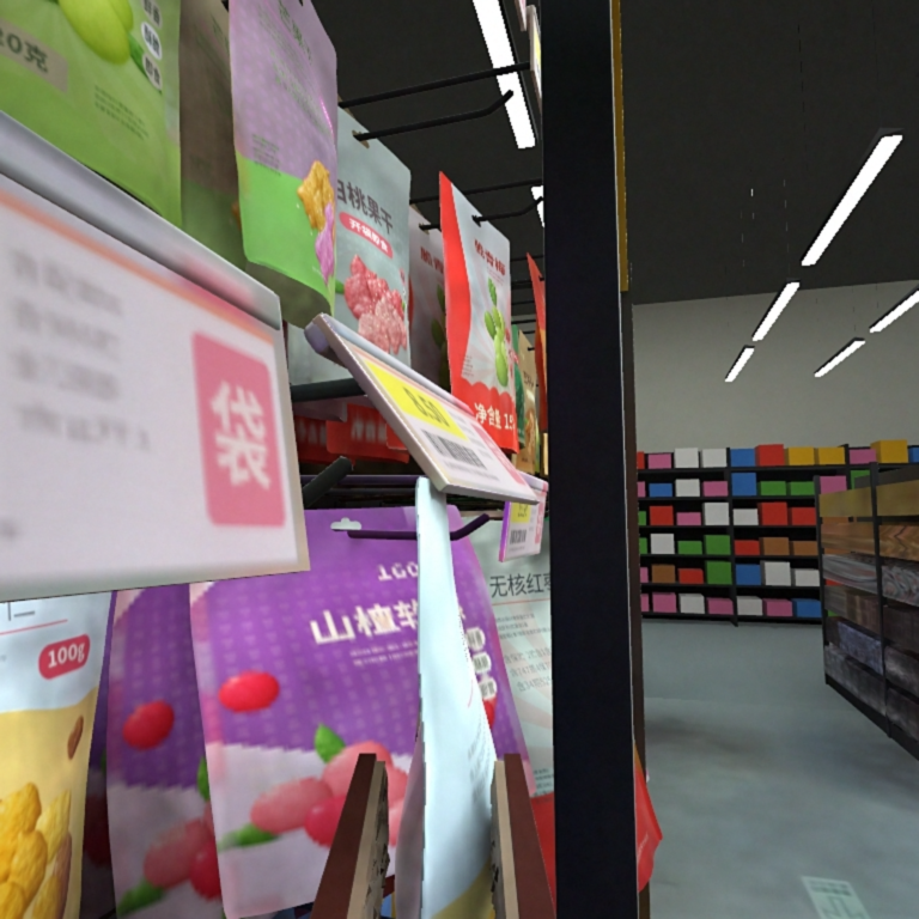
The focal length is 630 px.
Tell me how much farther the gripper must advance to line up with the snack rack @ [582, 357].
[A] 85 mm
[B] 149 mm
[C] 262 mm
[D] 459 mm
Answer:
B
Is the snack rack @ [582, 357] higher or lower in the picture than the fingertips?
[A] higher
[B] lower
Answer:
A
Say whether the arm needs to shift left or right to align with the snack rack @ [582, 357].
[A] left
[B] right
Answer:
B
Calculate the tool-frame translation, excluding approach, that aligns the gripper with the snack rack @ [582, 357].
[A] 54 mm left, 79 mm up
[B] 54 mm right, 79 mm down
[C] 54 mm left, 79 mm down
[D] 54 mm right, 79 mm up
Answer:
D
